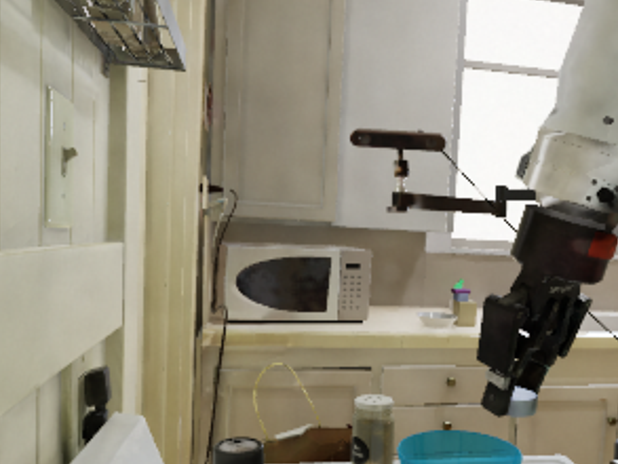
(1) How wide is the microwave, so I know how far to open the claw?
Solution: 0.26 m, roughly.
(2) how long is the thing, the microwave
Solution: 0.50 m.
